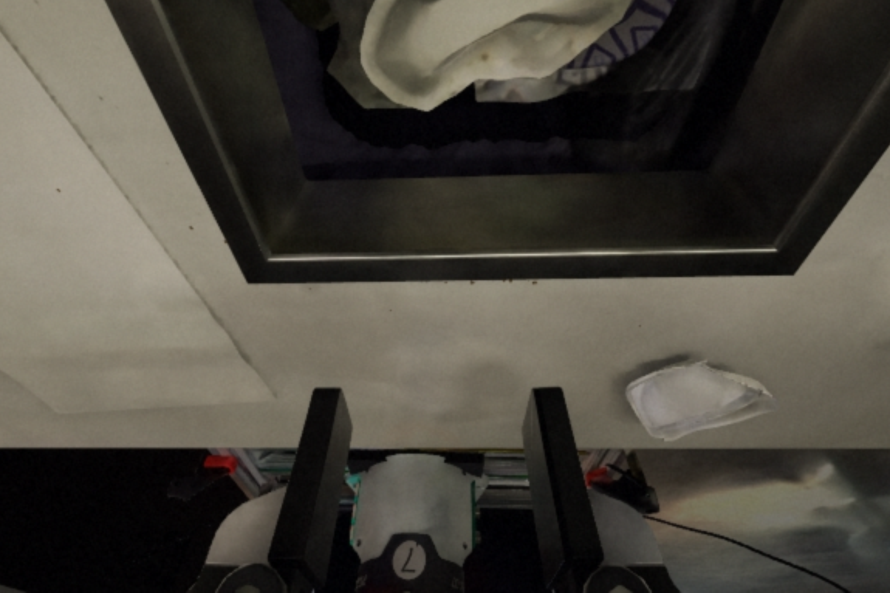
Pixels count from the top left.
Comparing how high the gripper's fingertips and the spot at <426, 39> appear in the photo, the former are lower.
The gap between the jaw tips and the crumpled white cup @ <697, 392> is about 0.236 m.
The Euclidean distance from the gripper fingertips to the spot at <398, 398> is 0.209 m.
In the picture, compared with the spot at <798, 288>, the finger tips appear lower.
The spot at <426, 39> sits 0.238 m from the gripper's fingertips.
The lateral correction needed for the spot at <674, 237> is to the right.
